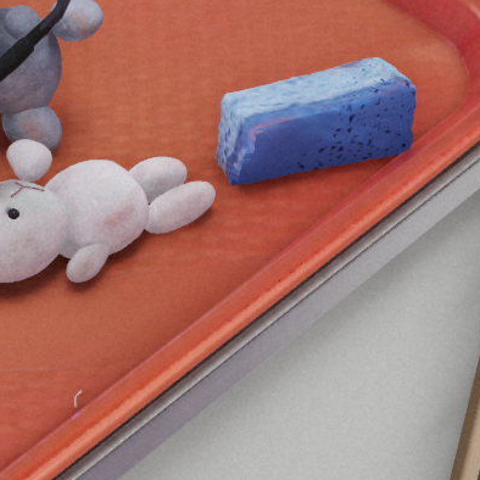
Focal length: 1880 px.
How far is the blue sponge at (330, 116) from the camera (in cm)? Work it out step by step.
Physical size ≈ 7.1 cm
Opposite edges: (218, 138), (415, 100)
Apparent size = √((415 − 218)² + (138 − 100)²) = 201 px
Distance = focal length × physical size ÷ apparent size = 1880 × 7.1 ÷ 201 = 66.4 cm
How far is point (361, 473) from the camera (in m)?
0.79
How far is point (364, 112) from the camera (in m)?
0.65
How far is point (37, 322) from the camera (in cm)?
59.9
